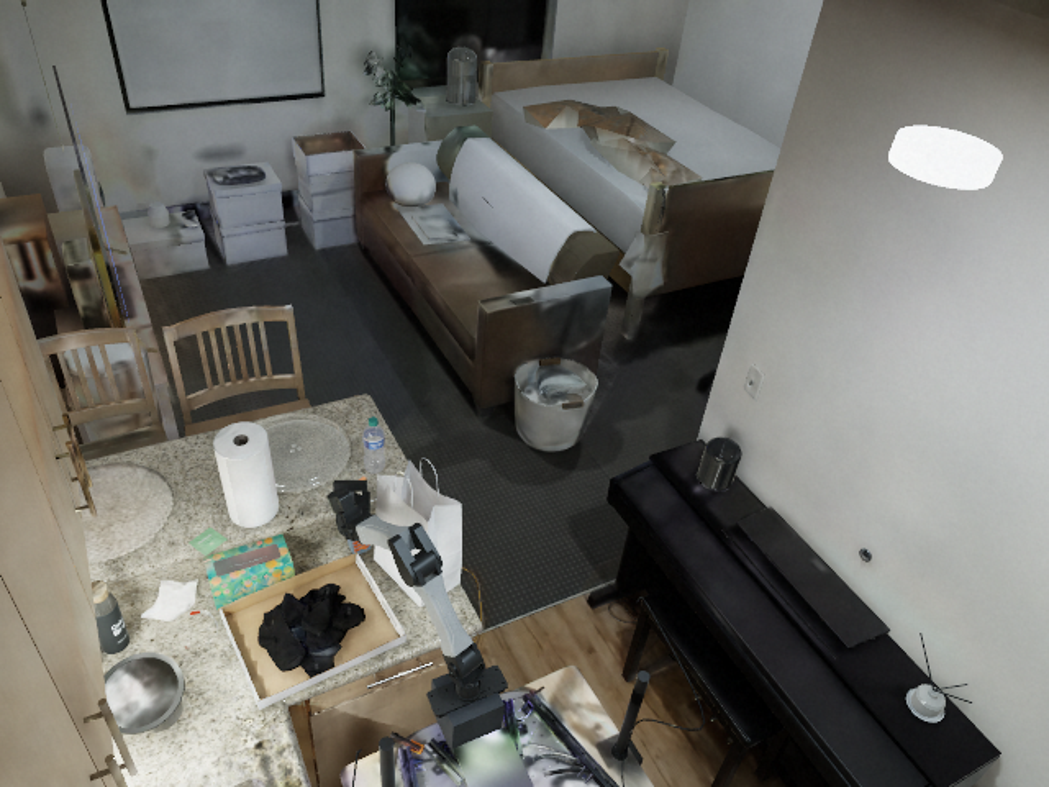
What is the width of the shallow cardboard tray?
0.41m
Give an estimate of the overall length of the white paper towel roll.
0.31m
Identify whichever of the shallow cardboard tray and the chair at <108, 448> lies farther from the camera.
the chair
